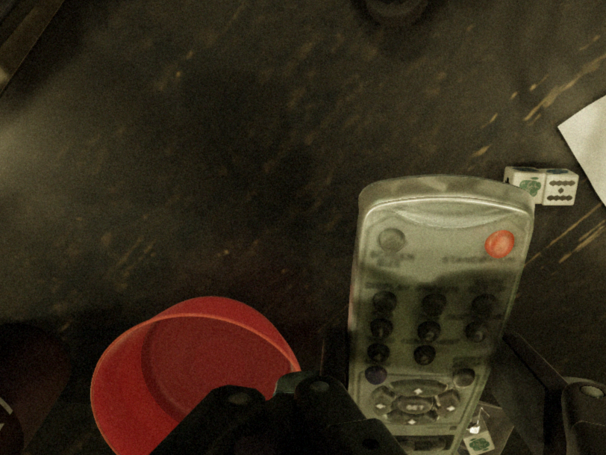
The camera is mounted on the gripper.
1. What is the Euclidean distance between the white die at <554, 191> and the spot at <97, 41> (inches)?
About 9.4 inches.
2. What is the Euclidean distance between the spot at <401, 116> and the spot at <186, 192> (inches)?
About 4.8 inches.
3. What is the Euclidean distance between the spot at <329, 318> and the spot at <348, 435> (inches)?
About 8.2 inches.
